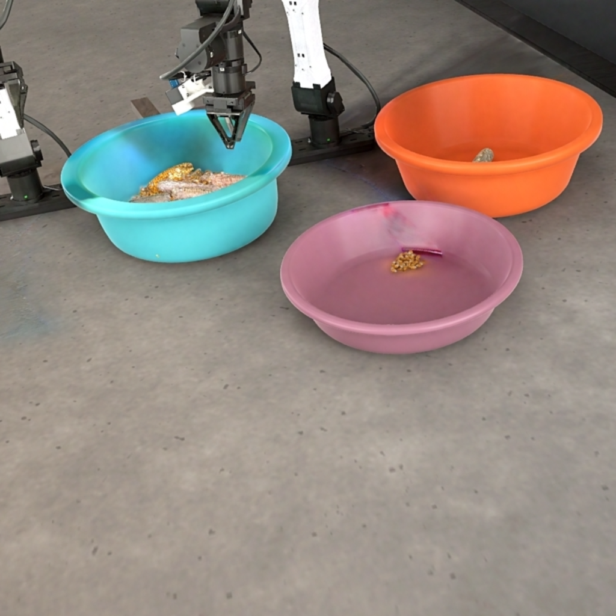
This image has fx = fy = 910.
What depth does the camera see the pink plastic basin @ (350, 248) at?
[1] 0.5 meters
[2] 0.9 meters
[3] 1.5 meters
Answer:
[3] 1.5 meters
Depth estimate for the slim yellow cob @ (153, 189), please.
[1] 3.1 meters
[2] 1.8 meters
Answer:
[2] 1.8 meters
distance from camera to the kernels @ (399, 261)?
[1] 0.8 meters
[2] 0.2 meters
[3] 0.4 meters
[4] 1.5 meters
Answer:
[4] 1.5 meters
Range to the orange plastic tub @ (547, 126)?
[1] 1.8 meters
[2] 2.9 meters
[3] 4.6 meters
[4] 7.4 meters
Answer:
[1] 1.8 meters
